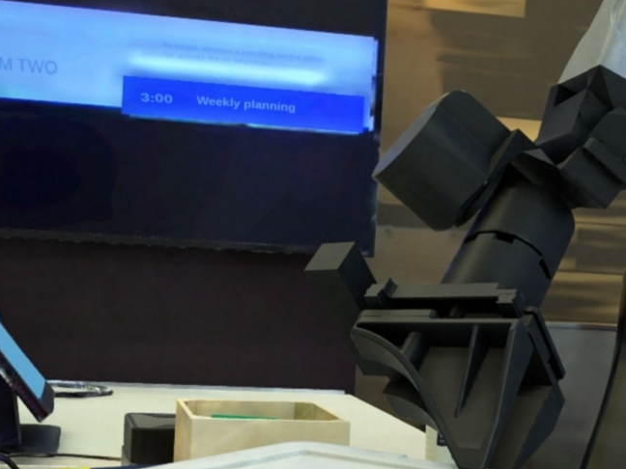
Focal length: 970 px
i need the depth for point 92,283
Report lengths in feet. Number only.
6.5
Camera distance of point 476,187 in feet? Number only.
1.8
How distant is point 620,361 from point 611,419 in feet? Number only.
0.3
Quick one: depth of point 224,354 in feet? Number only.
6.6
